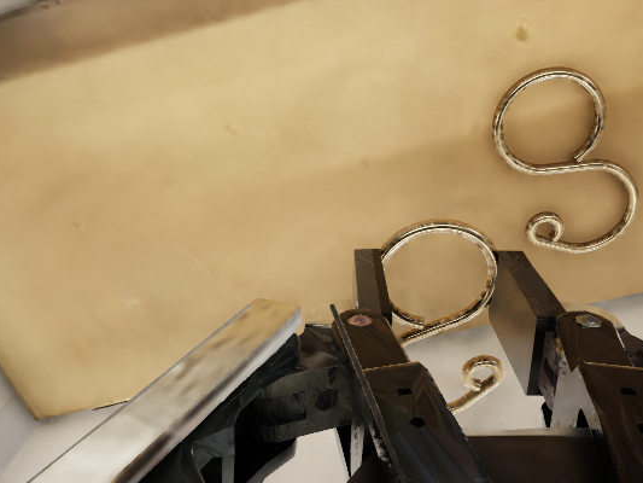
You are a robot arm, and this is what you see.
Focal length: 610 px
In terms of depth, which comes first from the camera: the metal wire hook near (500, 109) or the point at (378, 274)? Answer in JSON.
=> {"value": "point at (378, 274)"}
In terms of depth, which comes first from the camera: the point at (170, 460) or the point at (498, 149)? Answer in JSON.
=> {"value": "point at (170, 460)"}
In terms of depth, which comes first from the camera: the point at (222, 292) or the point at (62, 0)? Answer in JSON.
=> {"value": "point at (62, 0)"}
